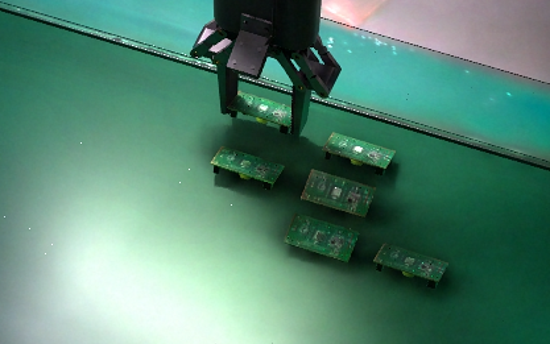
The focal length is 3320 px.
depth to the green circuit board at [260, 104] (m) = 2.82
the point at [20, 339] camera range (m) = 2.70
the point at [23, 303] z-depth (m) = 2.73
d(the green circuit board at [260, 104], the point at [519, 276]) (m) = 0.27
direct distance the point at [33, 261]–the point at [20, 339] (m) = 0.08
